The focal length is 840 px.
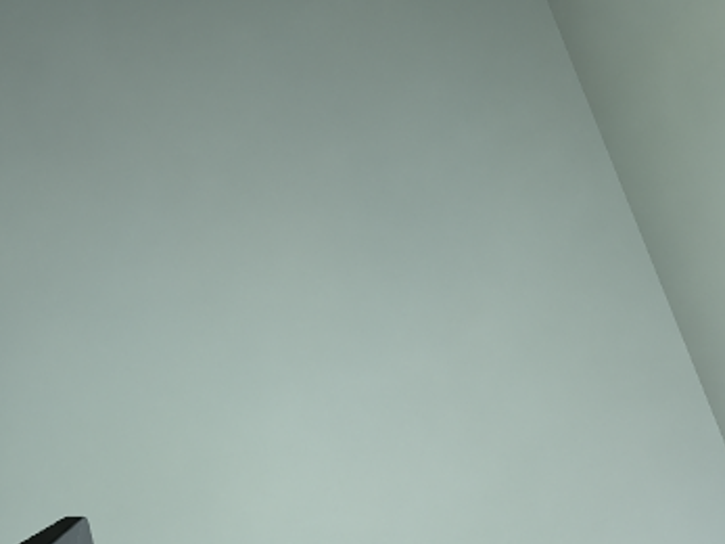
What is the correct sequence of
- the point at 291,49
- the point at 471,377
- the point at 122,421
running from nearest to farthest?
1. the point at 122,421
2. the point at 471,377
3. the point at 291,49

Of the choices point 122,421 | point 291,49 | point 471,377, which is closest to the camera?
point 122,421

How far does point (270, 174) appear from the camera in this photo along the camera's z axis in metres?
1.498

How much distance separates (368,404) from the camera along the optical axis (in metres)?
1.387

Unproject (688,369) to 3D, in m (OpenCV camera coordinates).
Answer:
(0.643, 0.191, 1.632)

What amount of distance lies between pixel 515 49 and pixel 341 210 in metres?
0.618

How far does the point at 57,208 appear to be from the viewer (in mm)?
1348

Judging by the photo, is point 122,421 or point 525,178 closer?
point 122,421

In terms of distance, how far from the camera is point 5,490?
116.9cm

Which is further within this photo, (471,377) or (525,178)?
(525,178)

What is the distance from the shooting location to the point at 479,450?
1.418m

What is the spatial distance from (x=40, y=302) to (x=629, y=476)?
1034 mm

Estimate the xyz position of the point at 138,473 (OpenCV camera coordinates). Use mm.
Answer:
(-320, 289, 1232)

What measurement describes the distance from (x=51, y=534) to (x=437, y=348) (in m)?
1.377

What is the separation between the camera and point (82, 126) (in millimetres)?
1417

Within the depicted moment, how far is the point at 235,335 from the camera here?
1.359m

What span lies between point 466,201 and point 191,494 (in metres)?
0.744

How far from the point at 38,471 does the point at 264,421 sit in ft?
1.065

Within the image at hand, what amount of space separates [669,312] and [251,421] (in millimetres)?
882

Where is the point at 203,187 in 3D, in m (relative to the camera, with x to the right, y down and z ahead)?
(-0.271, -0.146, 1.445)

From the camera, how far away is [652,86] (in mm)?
1648

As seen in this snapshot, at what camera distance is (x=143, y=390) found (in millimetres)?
1280
